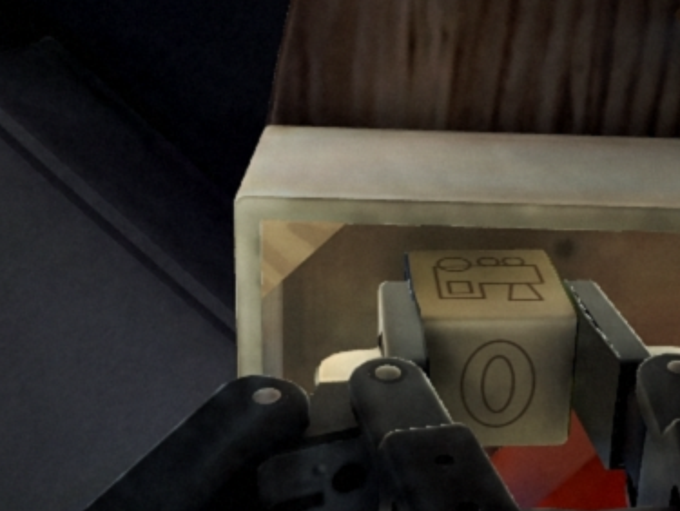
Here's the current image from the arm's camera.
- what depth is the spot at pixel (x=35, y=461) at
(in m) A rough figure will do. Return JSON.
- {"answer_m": 0.99}
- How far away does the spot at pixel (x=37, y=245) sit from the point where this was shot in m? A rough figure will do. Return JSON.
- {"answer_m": 0.92}
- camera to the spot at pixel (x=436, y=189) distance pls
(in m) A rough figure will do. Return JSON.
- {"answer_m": 0.15}
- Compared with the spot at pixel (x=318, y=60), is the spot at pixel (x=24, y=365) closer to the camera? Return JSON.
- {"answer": false}
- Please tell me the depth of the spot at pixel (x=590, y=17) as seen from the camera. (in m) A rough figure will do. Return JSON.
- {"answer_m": 0.19}
